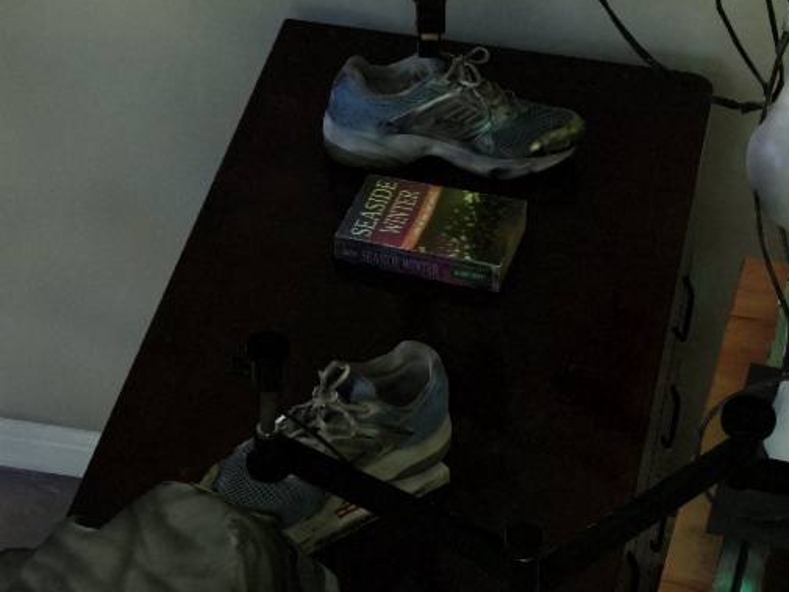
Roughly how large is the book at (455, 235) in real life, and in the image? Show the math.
Physical size ≈ 17.2 cm
Endpoints: (347, 214), (516, 247)
Apparent size = sqrt((516 - 347)^2 + (247 - 214)^2) = 172 px
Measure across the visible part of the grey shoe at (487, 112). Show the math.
Physical size ≈ 26.4 cm
Endpoints: (328, 100), (584, 120)
Apparent size = sqrt((584 - 328)^2 + (120 - 100)^2) = 257 px
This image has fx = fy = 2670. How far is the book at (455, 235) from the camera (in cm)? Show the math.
Depth = focal length * physical size / apparent size = 2670 * 17.2 / 172 = 267.0 cm
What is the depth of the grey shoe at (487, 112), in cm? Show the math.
Depth = focal length * physical size / apparent size = 2670 * 26.4 / 257 = 274.3 cm
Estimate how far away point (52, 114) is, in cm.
316.7
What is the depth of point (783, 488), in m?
2.064
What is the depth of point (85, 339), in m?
3.370
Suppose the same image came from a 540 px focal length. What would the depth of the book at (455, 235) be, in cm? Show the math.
Depth = focal length * physical size / apparent size = 540 * 17.2 / 172 = 54.0 cm
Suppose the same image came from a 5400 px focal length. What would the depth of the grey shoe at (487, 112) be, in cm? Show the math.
Depth = focal length * physical size / apparent size = 5400 * 26.4 / 257 = 554.7 cm
